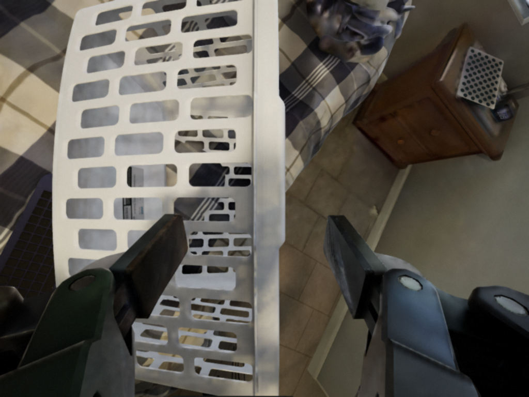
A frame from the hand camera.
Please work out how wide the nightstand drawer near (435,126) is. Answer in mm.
221mm
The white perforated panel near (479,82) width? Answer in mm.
194mm
